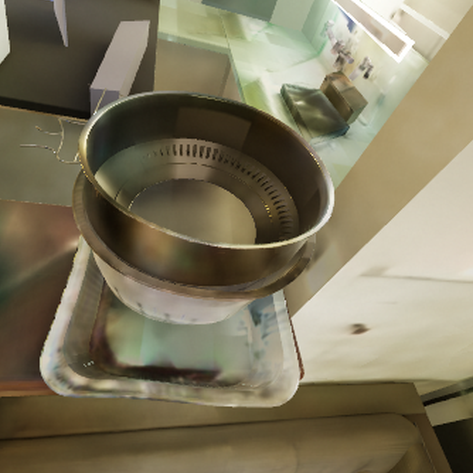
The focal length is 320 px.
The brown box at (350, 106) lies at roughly 125.7 centimetres from the camera.
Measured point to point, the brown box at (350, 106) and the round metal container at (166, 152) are 111.1 centimetres apart.
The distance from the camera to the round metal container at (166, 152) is 39.9 centimetres.
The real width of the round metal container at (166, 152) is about 23.3 centimetres.
